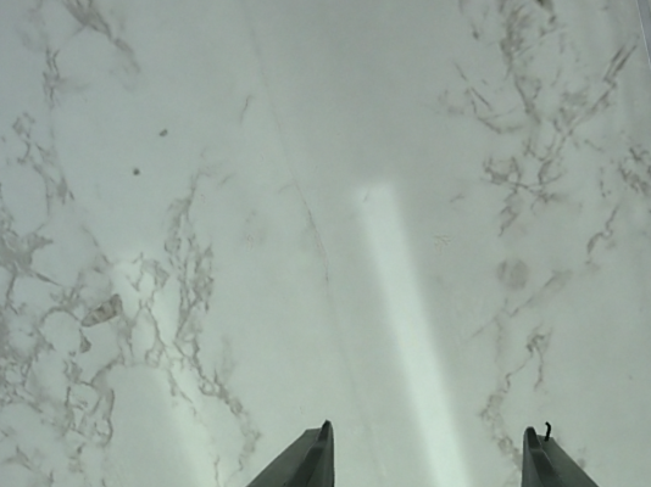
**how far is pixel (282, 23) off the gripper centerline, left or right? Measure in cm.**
6.1 to the left

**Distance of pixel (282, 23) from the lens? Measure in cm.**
31.2

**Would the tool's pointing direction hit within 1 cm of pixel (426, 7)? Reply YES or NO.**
NO

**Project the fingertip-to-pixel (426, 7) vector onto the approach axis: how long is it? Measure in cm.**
20.5

